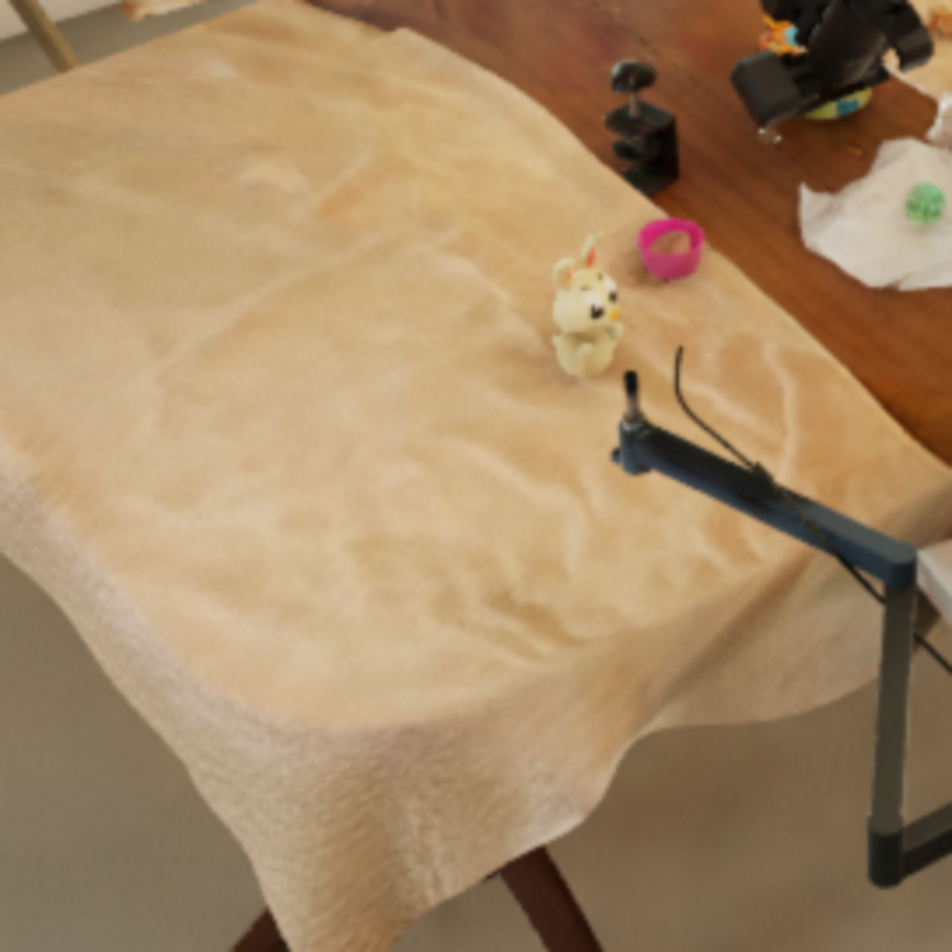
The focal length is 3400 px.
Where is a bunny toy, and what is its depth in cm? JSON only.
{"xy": [593, 320], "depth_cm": 281.9}
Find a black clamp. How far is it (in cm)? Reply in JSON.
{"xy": [656, 148], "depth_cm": 308.4}
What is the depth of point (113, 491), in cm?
277.7
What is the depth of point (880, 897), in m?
3.394
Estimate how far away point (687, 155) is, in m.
3.146
